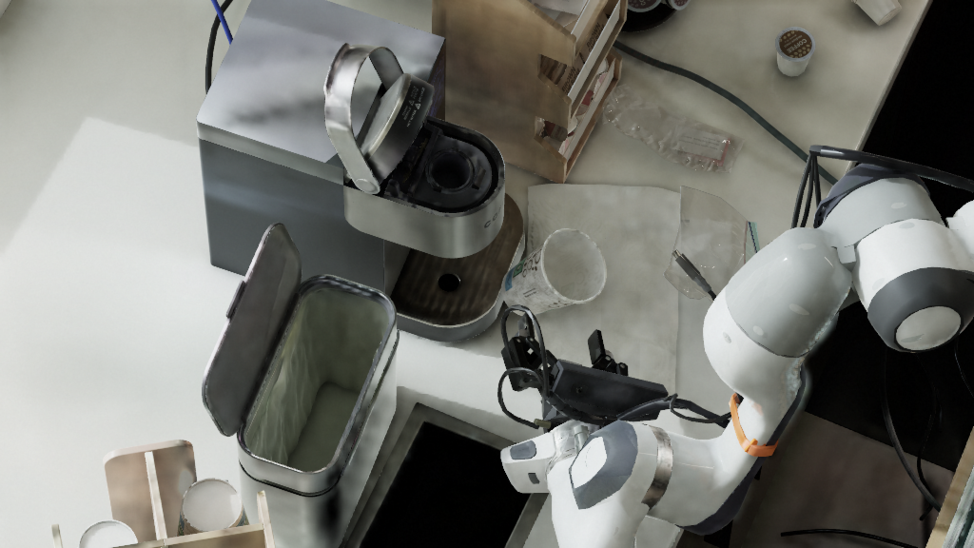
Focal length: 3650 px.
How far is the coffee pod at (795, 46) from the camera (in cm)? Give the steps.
True size ≈ 6.1 cm
Edges: (795, 26), (795, 75)
Apparent size = 75 - 26 = 49 px
Distance from the camera = focal length * true size / apparent size = 3650 * 6.1 / 49 = 454.4 cm
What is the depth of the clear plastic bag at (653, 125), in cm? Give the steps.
True size ≈ 17.4 cm
Edges: (603, 102), (734, 163)
Apparent size = sqrt((734 - 603)^2 + (163 - 102)^2) = 145 px
Distance from the camera = focal length * true size / apparent size = 3650 * 17.4 / 145 = 438.0 cm
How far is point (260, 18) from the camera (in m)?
4.095
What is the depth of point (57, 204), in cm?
434.6
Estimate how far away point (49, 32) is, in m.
4.463
